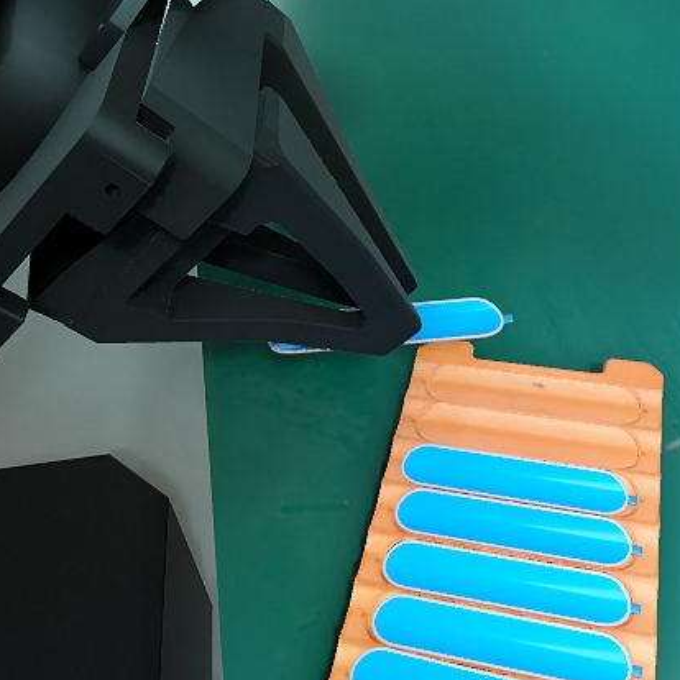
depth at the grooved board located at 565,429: 26 cm
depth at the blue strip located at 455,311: 24 cm
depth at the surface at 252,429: 29 cm
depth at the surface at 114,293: 19 cm
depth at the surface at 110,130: 14 cm
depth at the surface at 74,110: 15 cm
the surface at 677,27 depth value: 44 cm
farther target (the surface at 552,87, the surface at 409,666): The surface at 552,87
